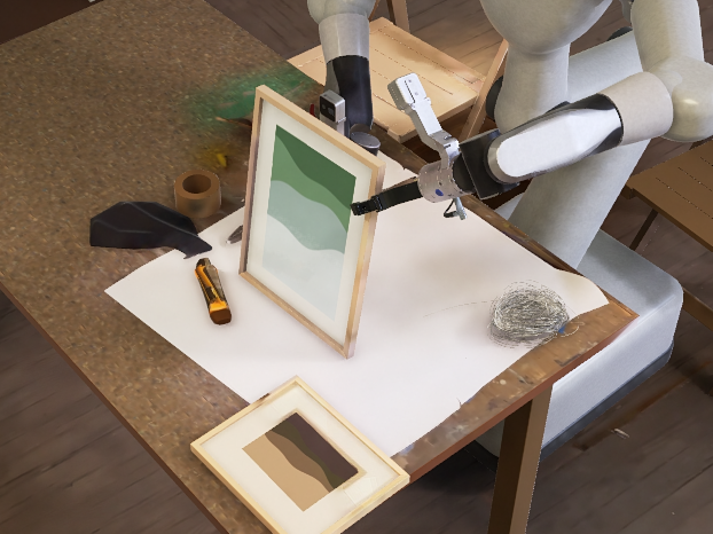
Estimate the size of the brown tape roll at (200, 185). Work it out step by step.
True size ~ 9.6 cm
Opposite edges: (197, 169), (197, 218)
Size in the image = 218 - 169 = 49 px
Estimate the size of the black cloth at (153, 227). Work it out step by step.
True size ~ 20.3 cm
Opposite edges: (90, 219), (197, 233)
Size in the image = sqrt((197 - 90)**2 + (233 - 219)**2) = 108 px
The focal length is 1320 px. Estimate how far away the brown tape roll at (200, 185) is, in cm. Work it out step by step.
Depth = focal length * true size / size in the image = 1320 * 9.6 / 49 = 258.6 cm
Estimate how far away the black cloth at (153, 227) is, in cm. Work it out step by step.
Depth = focal length * true size / size in the image = 1320 * 20.3 / 108 = 248.1 cm
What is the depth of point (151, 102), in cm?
269.4
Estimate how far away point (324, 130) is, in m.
2.006
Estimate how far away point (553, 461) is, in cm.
292.3
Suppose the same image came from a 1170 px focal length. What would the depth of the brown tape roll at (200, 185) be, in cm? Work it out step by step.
Depth = focal length * true size / size in the image = 1170 * 9.6 / 49 = 229.2 cm
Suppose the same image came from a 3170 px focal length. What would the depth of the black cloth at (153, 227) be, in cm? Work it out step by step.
Depth = focal length * true size / size in the image = 3170 * 20.3 / 108 = 595.8 cm
